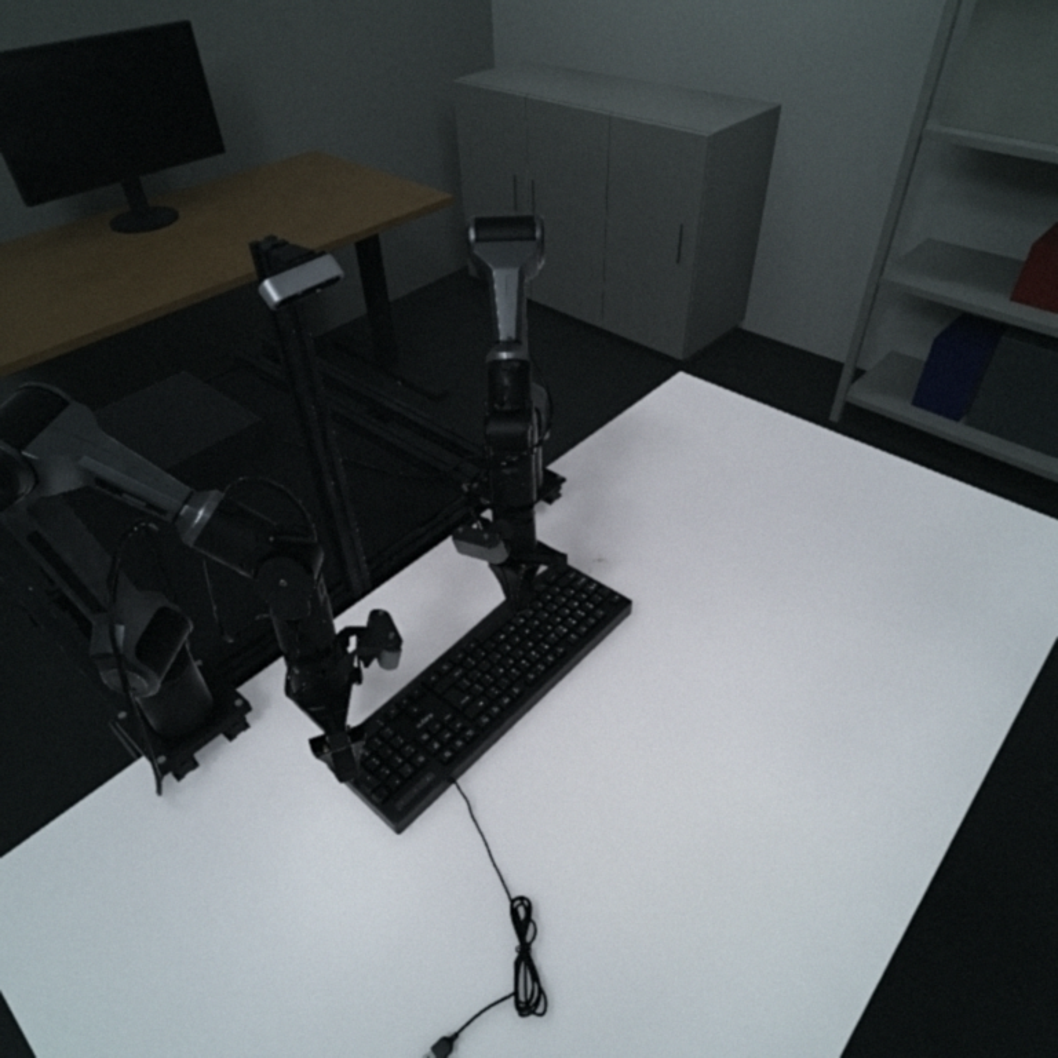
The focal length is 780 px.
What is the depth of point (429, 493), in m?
1.32
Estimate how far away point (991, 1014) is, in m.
1.38
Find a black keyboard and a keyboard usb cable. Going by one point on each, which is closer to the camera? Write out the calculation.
Black keyboard: at (464, 675), depth ~ 100.7 cm
Keyboard usb cable: at (445, 1042), depth ~ 71.4 cm
Comparison: 71.4 < 100.7
Answer: keyboard usb cable
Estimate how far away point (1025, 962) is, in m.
1.44
